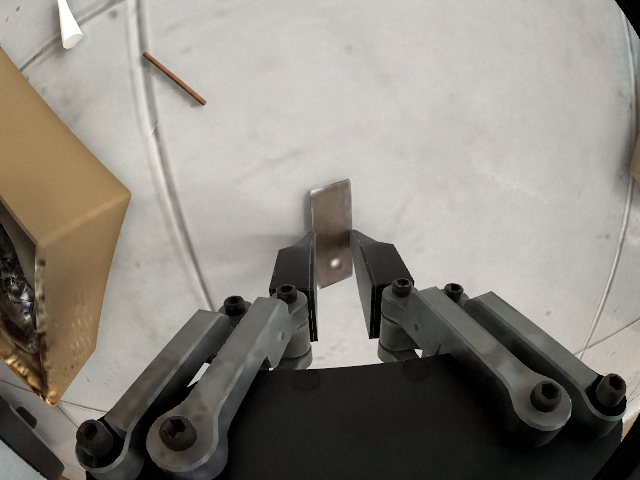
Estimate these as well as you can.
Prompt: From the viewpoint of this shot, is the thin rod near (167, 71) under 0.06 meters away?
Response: No

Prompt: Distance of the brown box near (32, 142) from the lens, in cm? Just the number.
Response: 8.4

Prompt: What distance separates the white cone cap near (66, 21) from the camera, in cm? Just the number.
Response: 8.1

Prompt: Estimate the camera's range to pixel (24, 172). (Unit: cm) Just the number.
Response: 7.4

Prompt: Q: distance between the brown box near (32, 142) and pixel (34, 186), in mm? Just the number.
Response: 32

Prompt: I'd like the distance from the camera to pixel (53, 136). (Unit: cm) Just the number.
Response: 9.8

